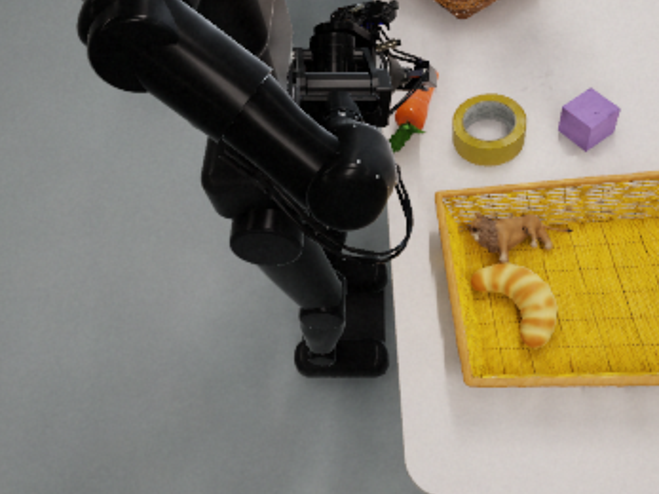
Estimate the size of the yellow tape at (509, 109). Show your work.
Real span ≈ 12.1 cm
Edge pixels: (489, 93), (489, 166)
Span in pixels = 166 − 93 = 73 px
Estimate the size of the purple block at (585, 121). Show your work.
Real span ≈ 7.9 cm
Edge pixels: (571, 140), (605, 97)
Span in pixels = √((605 − 571)² + (140 − 97)²) = 55 px
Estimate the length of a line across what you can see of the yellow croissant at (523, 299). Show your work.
Real span ≈ 11.3 cm
Edge pixels: (492, 266), (553, 332)
Span in pixels = √((553 − 492)² + (332 − 266)²) = 90 px
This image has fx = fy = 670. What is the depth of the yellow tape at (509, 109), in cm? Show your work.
Distance from the camera = focal length × real span ÷ span in pixels = 670 × 12.1 ÷ 73 = 111.1 cm
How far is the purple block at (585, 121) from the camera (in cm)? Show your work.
Distance from the camera = focal length × real span ÷ span in pixels = 670 × 7.9 ÷ 55 = 96.2 cm
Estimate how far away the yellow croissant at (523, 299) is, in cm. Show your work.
Distance from the camera = focal length × real span ÷ span in pixels = 670 × 11.3 ÷ 90 = 84.1 cm
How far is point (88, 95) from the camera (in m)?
2.46
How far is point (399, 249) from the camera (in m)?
0.68
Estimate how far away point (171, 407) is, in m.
1.72
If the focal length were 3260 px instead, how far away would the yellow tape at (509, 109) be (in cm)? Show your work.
Distance from the camera = focal length × real span ÷ span in pixels = 3260 × 12.1 ÷ 73 = 540.4 cm
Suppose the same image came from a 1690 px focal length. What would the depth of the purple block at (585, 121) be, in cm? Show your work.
Distance from the camera = focal length × real span ÷ span in pixels = 1690 × 7.9 ÷ 55 = 242.7 cm
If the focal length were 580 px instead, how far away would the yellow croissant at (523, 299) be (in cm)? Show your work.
Distance from the camera = focal length × real span ÷ span in pixels = 580 × 11.3 ÷ 90 = 72.8 cm
